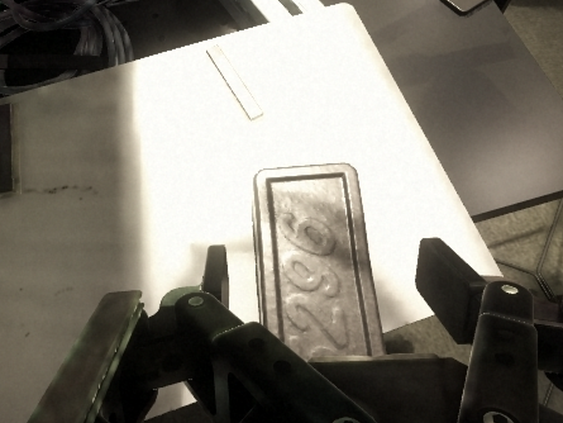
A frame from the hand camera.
As far as I can tell, the black cable strap near (36,62) is 28.5 centimetres from the camera.
As far as I can tell, point (23,247) is 21.5 centimetres from the camera.
The straight-line distance between the black cable strap near (36,62) and point (238,18) is 15.0 centimetres.
Between point (214,310) and point (390,193), the one that comes first in depth is point (214,310).
The camera's distance to point (561,346) comes out to 11.8 centimetres.
Relative to the camera, point (238,18) sits at a depth of 33.4 centimetres.
For point (473,17) versus point (501,236), the deeper object is point (501,236).
